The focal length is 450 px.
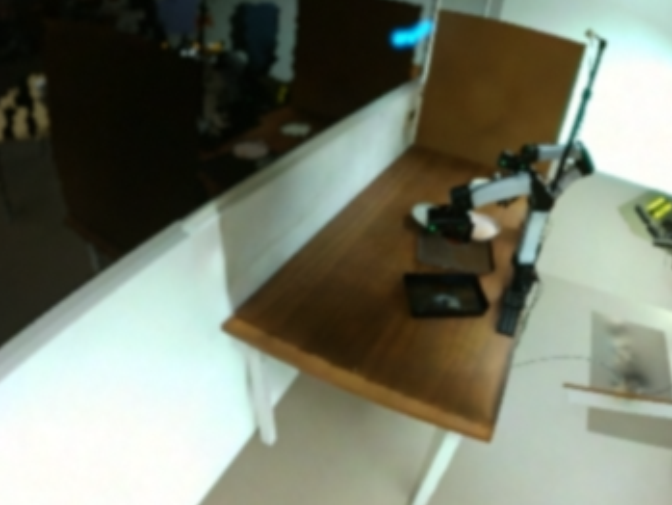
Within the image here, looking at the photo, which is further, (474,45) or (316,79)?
(474,45)

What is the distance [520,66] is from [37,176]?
210.4cm

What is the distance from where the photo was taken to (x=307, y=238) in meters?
1.653

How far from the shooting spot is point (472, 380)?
1193 millimetres

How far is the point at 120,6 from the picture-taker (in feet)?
2.116

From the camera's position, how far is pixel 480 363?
124.5 cm

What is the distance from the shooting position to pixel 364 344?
129.1 cm

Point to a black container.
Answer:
(453, 297)

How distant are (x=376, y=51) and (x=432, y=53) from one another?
2.128 ft

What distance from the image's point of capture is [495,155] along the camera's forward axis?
2284mm

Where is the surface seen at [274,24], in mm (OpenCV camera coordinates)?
(-177, -576, 1047)

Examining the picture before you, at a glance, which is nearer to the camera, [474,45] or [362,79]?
[362,79]

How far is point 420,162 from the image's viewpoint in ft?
7.484

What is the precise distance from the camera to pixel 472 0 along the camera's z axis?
271.9 centimetres

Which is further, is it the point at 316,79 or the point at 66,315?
the point at 316,79

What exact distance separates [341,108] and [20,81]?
1.207m

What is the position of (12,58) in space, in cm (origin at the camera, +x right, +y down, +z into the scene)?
(-50.4, -25.8, 51.6)

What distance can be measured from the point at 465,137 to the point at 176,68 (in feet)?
6.016
